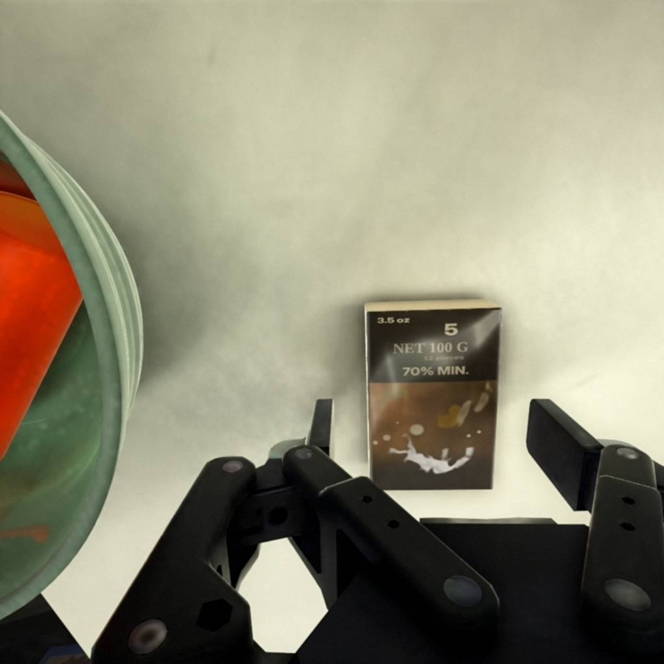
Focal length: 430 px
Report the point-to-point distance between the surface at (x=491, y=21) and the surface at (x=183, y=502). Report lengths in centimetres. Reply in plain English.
The Euclidean distance from the surface at (x=491, y=21) to the surface at (x=183, y=502) measures 18.1 cm.

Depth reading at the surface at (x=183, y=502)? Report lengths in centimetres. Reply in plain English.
The surface at (x=183, y=502) is at a depth of 9.9 cm.

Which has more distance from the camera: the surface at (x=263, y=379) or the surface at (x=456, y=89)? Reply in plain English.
Comparing the surface at (x=456, y=89) with the surface at (x=263, y=379), the object at greater depth is the surface at (x=263, y=379).

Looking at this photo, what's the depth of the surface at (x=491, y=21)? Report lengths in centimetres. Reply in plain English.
The distance between the lens and the surface at (x=491, y=21) is 15.2 cm.

